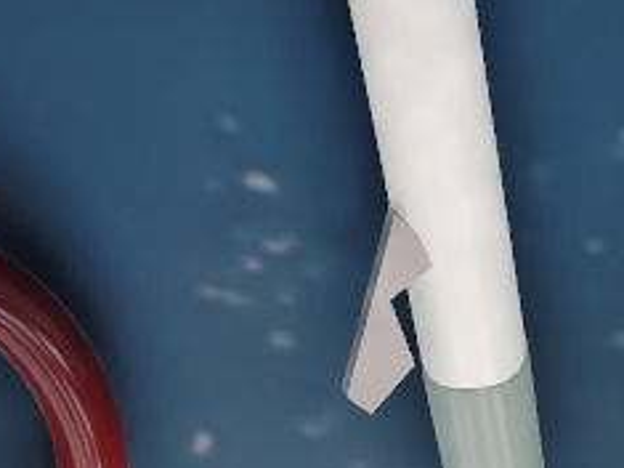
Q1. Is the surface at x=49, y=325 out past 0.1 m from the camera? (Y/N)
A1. Y.

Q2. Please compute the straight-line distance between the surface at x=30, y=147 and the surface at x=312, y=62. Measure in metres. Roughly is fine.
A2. About 0.03 m.

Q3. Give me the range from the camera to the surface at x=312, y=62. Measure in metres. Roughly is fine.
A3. About 0.20 m.

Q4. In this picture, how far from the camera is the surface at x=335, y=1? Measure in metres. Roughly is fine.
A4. About 0.19 m.

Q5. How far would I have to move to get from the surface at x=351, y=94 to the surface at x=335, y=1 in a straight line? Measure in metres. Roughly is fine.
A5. About 0.01 m.

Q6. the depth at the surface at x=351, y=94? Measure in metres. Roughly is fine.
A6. About 0.20 m.

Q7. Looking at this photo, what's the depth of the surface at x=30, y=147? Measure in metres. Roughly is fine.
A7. About 0.20 m.

